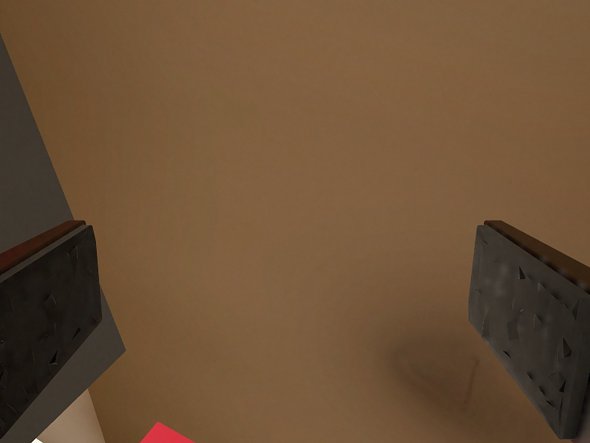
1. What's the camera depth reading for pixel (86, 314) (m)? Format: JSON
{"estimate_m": 0.109}
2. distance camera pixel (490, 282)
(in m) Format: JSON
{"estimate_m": 0.105}
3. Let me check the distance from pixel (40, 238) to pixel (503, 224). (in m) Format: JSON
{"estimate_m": 0.098}
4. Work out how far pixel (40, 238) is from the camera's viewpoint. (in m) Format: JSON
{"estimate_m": 0.100}
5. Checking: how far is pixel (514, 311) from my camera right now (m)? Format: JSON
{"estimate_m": 0.093}
